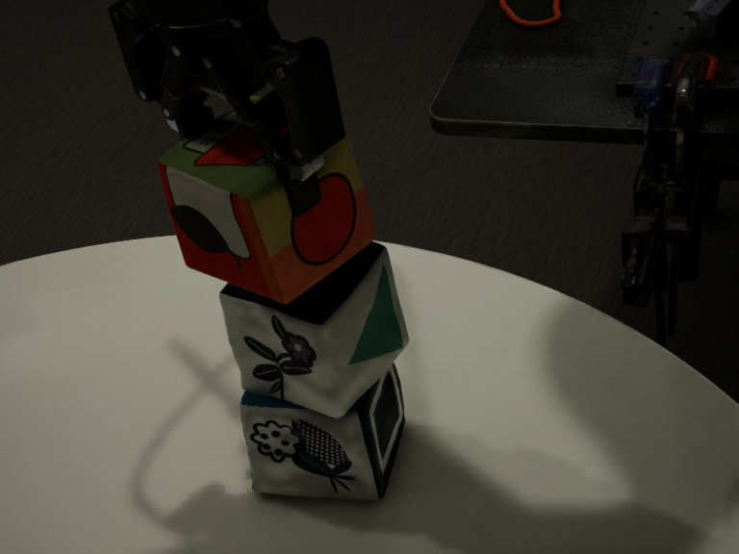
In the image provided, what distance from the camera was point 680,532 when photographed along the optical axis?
856mm

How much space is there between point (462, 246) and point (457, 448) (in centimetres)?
141.1

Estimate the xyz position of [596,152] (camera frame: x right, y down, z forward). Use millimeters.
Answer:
(389, -214, 2485)

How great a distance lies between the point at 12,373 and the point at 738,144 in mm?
571

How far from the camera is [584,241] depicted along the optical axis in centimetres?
229.6

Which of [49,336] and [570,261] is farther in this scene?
[570,261]

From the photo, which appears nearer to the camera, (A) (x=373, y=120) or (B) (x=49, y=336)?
(B) (x=49, y=336)

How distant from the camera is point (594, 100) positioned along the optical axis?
3.785 feet

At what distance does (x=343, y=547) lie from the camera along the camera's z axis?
0.891 m

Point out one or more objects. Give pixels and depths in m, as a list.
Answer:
- white patterned block [318,443]: 0.886 m

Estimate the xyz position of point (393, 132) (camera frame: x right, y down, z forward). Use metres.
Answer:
(0.043, -0.264, 2.643)

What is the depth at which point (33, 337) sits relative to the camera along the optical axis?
1109 mm

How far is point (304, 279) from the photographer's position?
783 mm

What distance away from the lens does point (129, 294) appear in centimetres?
113.0

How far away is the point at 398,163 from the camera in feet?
8.393

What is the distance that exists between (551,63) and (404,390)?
14.13 inches

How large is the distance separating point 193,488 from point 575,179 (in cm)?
158.0

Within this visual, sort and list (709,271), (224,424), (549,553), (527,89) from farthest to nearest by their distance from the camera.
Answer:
(709,271) → (527,89) → (224,424) → (549,553)
